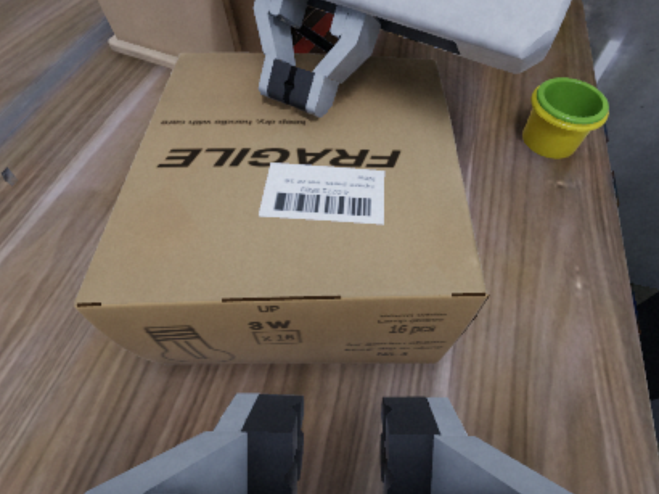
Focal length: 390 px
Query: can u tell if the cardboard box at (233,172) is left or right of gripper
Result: left
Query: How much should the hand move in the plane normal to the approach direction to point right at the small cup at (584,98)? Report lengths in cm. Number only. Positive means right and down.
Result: [17.9, -13.1]
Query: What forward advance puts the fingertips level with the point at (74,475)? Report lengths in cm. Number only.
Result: 8.6
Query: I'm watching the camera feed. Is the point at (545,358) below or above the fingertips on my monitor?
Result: above
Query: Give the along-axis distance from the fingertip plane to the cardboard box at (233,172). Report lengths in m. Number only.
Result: 0.086
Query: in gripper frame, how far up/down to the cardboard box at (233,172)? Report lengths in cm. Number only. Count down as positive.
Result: -6.4
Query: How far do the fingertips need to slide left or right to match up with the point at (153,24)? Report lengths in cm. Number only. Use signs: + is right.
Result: -16.6
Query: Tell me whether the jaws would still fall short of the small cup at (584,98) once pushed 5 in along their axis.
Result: yes
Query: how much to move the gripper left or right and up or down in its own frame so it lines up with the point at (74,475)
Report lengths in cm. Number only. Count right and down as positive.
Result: [-12.9, 7.6]
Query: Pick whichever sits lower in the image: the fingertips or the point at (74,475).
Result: the point at (74,475)
